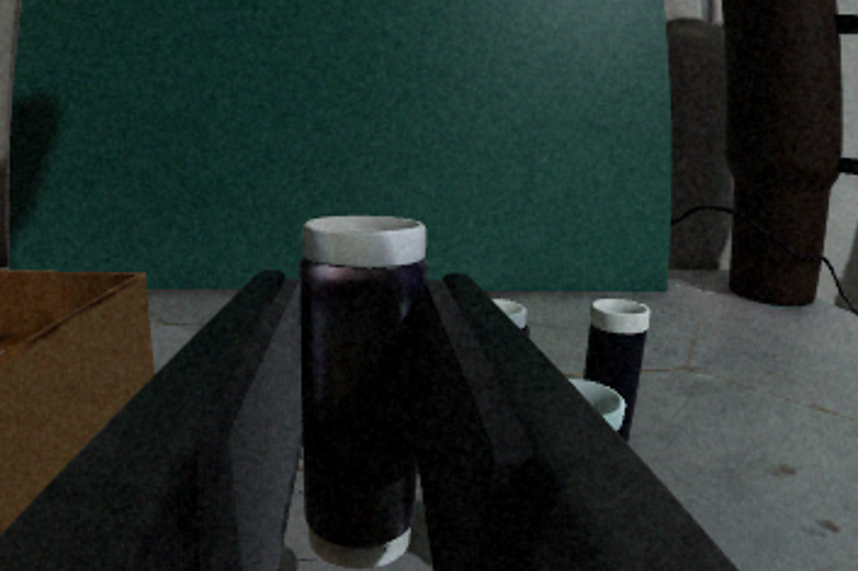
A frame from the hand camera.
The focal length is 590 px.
How much lateral travel brings the tool tip in line with the green board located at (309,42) (mm)? Reply in plain English.
Answer: Roughly 38 mm to the left for the green board.
How much lateral travel brings the tool tip in line with the brown tumbler located at (796,83) (mm)? Reply in plain English.
Answer: Roughly 305 mm to the right for the brown tumbler located at (796,83).
how far do the fingers have to go forward to get to the green board
I need it in mm. Reply in plain English.
Answer: 336 mm ahead.
